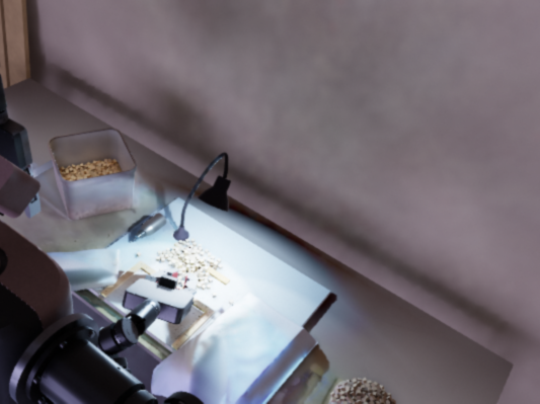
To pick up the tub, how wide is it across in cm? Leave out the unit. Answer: 26
